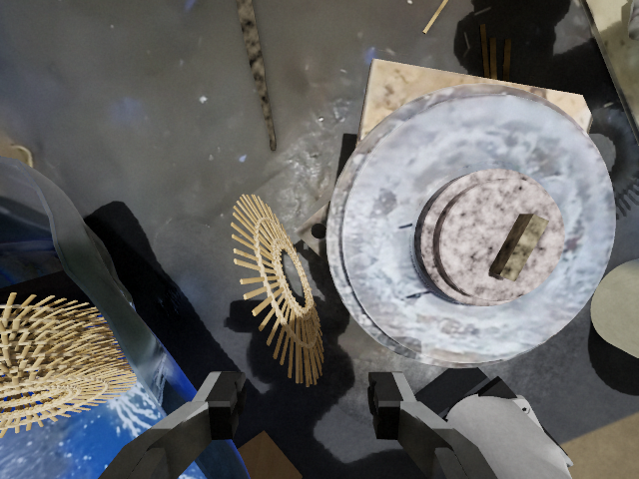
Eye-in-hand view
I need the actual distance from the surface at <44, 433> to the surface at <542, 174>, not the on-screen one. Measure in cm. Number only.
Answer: 82.8
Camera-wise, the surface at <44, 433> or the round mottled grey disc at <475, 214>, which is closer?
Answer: round mottled grey disc at <475, 214>
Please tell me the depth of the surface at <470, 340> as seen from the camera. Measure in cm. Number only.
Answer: 18.3
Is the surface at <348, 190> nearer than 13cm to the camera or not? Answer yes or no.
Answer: No.
